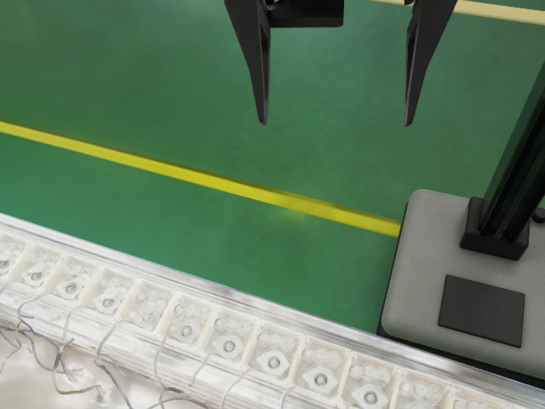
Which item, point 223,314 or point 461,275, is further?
point 461,275

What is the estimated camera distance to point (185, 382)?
0.554m

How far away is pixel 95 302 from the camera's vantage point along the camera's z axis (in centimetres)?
56.2

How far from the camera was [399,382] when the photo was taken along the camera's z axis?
1.573 feet

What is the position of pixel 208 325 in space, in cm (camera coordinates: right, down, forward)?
(-6.8, 12.7, 52.9)

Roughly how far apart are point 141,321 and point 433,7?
16.65 inches

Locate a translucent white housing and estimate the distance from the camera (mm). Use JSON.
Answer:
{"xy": [149, 294], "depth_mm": 565}

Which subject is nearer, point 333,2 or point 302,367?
point 333,2

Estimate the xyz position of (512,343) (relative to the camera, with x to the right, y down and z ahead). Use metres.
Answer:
(0.588, 0.342, 1.230)

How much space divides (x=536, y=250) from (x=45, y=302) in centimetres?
126.0

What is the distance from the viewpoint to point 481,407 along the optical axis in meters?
0.470

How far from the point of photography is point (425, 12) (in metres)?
0.285

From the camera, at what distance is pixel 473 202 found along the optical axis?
4.521 feet

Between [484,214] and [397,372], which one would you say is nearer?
[397,372]

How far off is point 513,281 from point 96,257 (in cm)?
111.6

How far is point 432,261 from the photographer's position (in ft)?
4.533

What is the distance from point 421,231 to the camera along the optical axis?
56.58 inches

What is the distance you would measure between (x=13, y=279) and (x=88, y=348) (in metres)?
0.121
